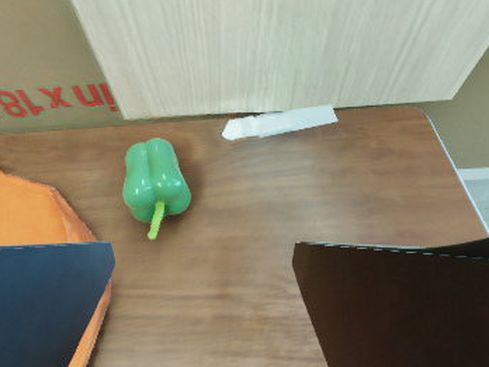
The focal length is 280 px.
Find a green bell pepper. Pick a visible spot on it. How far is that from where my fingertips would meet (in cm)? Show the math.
Where the fingertips would meet: pixel (203, 252), depth ≈ 10.9 cm
Green bell pepper: pixel (153, 200), depth ≈ 19.0 cm
Forward = object depth − fingertip depth = 19.0 − 10.9 = 8.1 cm
Right of the fingertips ≈ -3.8 cm
Down from the fingertips ≈ -1.0 cm
Total distance = √(forward² + right² + down²) = √(8.1² + (-3.8)² + (-1.0)²) = 9.0 cm
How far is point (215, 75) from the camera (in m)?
0.233
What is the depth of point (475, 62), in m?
0.221
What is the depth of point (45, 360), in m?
0.068
